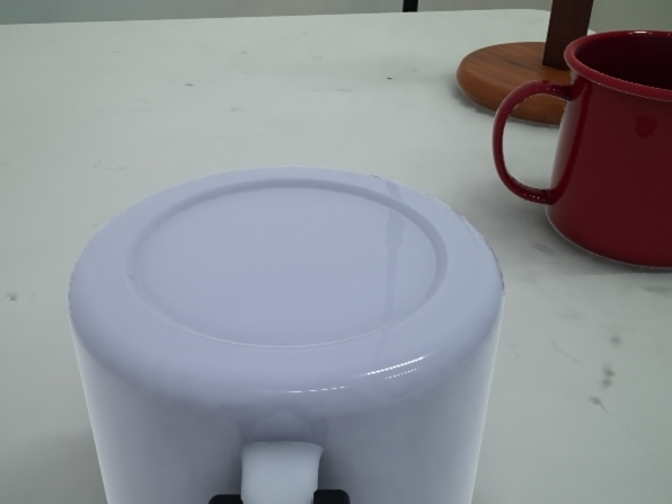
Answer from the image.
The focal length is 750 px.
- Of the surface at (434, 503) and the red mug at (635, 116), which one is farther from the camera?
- The red mug at (635, 116)
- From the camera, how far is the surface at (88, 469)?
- Approx. 0.243 m
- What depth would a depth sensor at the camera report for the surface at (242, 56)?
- Approx. 0.635 m
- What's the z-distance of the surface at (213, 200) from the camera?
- Approx. 0.192 m
